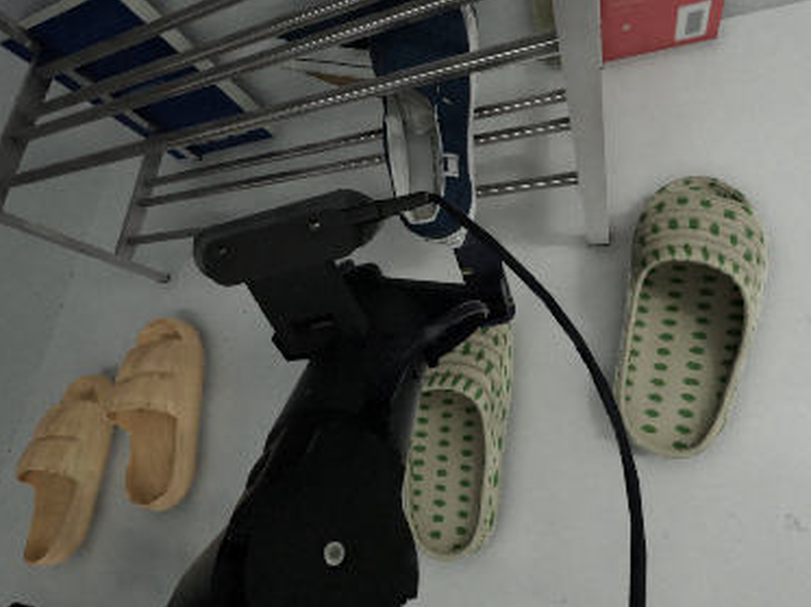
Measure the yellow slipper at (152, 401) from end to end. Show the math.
Physical span: about 24.9 cm
Endpoints: (143, 508), (160, 317)
Span in the image = sqrt((160 - 143)^2 + (508 - 317)^2) = 192 px
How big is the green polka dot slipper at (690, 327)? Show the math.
Physical span: about 25.1 cm
Endpoints: (674, 458), (709, 176)
Span in the image = sqrt((709 - 674)^2 + (458 - 176)^2) = 284 px
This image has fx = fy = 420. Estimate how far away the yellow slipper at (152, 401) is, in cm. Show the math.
Depth = focal length * physical span / span in the image = 420 * 24.9 / 192 = 54.5 cm
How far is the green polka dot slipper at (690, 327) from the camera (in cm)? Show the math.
Depth = focal length * physical span / span in the image = 420 * 25.1 / 284 = 37.1 cm
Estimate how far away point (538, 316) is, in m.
0.426
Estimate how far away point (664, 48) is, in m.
0.458
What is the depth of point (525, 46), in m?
0.251
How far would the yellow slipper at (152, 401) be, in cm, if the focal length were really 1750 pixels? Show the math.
Depth = focal length * physical span / span in the image = 1750 * 24.9 / 192 = 227.0 cm
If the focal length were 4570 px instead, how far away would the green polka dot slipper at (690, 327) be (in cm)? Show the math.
Depth = focal length * physical span / span in the image = 4570 * 25.1 / 284 = 403.9 cm
